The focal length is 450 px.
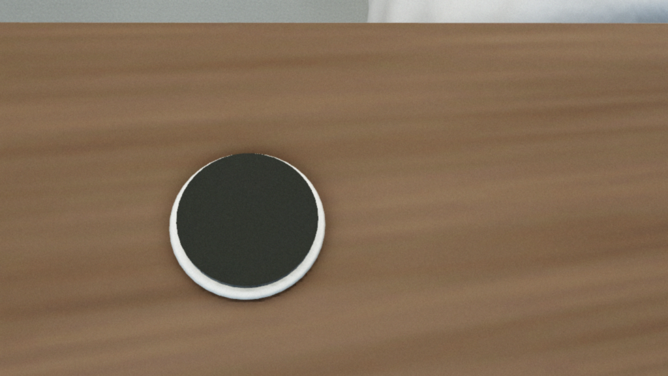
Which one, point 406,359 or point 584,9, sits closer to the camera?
point 406,359

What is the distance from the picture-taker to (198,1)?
1079 mm

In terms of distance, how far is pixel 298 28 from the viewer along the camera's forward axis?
17.8 cm

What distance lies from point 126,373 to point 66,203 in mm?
55

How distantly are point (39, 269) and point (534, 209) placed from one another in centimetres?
16.4

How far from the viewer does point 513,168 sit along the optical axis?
0.17m

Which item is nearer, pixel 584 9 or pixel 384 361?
pixel 384 361

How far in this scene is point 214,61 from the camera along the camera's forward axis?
166 mm

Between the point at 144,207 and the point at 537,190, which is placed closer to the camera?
the point at 144,207

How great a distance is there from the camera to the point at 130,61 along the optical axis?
0.527 feet

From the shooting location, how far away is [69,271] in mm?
131

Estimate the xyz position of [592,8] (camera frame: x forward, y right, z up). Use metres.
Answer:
(0.276, 0.160, 0.111)

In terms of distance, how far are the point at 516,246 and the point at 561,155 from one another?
0.148 feet

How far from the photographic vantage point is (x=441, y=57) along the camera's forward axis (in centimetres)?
18.4

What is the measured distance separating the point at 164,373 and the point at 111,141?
0.250 ft

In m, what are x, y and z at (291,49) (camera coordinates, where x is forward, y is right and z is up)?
(0.174, -0.016, 0.054)

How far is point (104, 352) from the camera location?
0.407 feet
